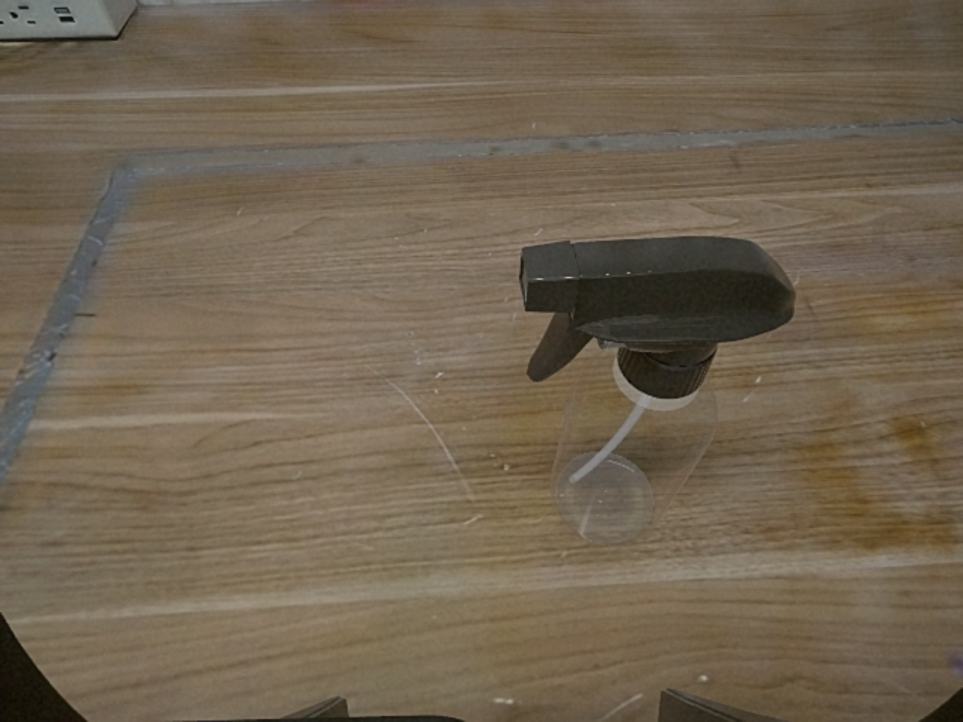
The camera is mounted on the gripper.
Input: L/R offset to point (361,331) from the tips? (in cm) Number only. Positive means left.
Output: 8.2
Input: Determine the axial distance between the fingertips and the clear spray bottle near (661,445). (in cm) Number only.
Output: 9.6
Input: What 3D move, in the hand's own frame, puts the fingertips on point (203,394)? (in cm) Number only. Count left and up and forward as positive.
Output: 17.1, -1.9, 23.0
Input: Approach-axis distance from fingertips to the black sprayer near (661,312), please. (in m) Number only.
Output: 0.075
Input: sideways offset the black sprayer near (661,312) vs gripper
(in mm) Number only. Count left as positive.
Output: -51
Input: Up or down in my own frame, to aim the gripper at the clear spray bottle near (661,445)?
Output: up
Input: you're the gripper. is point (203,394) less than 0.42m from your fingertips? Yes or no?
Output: yes
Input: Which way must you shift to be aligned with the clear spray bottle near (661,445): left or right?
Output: right
